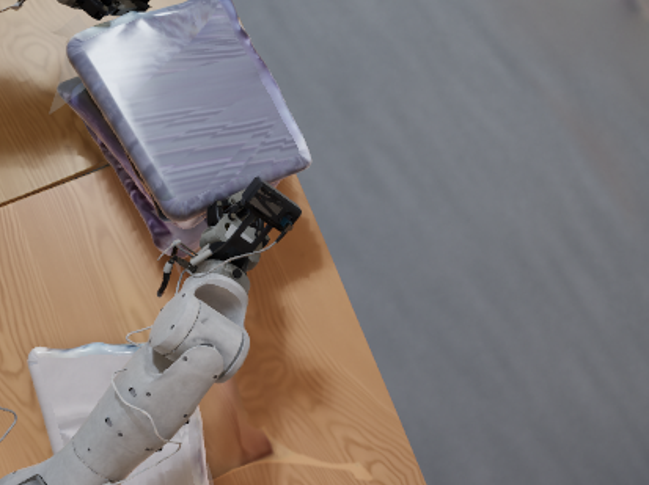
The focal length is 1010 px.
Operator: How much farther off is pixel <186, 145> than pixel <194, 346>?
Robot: about 0.18m
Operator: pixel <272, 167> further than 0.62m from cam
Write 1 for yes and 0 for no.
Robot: 1
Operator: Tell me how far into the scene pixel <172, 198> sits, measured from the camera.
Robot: about 1.32m
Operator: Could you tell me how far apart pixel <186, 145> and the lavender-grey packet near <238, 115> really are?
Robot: about 0.08m
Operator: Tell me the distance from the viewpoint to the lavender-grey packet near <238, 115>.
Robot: about 1.36m
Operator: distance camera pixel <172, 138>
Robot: about 1.33m
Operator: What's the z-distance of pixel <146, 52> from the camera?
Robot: about 1.35m
